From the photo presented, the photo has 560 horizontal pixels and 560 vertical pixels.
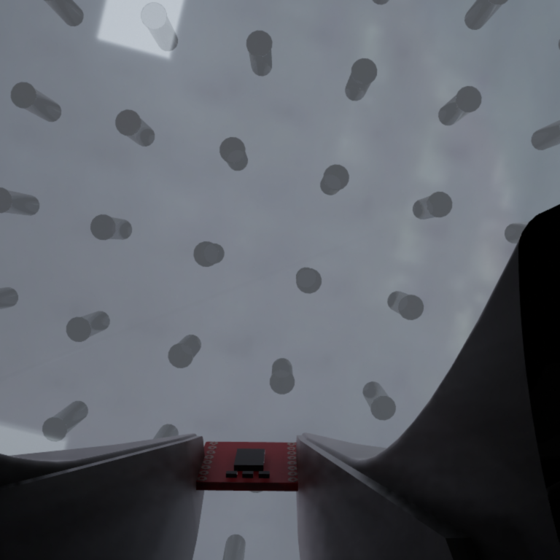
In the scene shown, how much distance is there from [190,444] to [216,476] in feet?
0.040

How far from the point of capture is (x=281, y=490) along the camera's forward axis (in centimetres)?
9.7

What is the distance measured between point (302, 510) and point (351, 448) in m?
0.032

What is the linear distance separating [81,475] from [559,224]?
4.4 centimetres

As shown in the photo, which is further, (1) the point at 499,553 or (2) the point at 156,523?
(2) the point at 156,523

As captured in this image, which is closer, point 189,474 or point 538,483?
point 538,483

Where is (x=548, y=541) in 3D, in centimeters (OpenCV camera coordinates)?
(0.8, 0.7, 1.5)

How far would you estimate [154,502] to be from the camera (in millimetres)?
69

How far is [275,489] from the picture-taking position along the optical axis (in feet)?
0.319

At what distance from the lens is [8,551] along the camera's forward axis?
3.5 centimetres

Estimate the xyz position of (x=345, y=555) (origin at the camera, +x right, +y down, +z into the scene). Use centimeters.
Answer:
(0.5, 2.3, 4.5)

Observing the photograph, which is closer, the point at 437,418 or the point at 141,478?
the point at 437,418

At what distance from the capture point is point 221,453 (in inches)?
4.33

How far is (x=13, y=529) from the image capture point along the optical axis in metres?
0.036

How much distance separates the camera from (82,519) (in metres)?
0.047

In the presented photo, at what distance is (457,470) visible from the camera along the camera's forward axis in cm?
2.2

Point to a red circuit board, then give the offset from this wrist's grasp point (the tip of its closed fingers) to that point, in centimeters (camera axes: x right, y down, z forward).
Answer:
[213,474], offset (-0.6, 0.1, -0.8)
